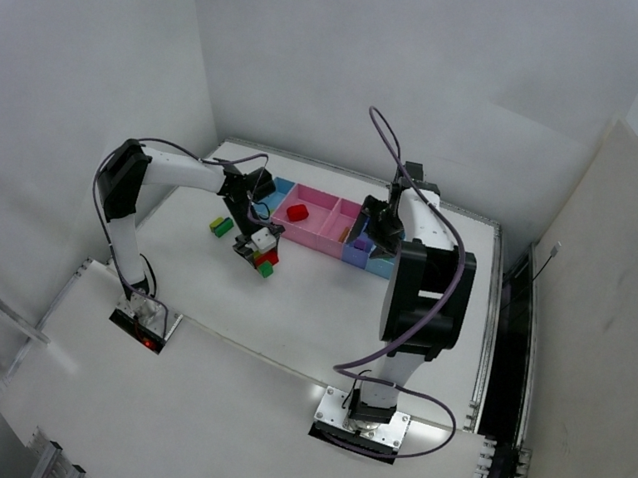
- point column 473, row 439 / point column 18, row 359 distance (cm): 128.9
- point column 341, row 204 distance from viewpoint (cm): 98.9
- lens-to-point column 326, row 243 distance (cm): 88.3
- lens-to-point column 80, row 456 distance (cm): 50.9
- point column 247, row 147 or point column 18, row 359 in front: point column 18, row 359
